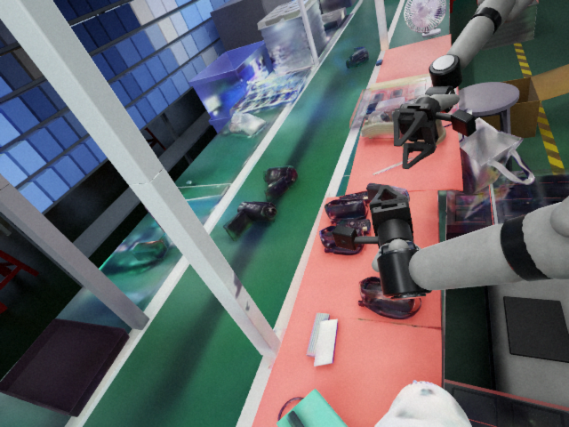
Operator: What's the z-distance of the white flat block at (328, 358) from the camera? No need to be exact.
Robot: 62 centimetres
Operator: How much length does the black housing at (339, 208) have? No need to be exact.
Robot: 11 centimetres
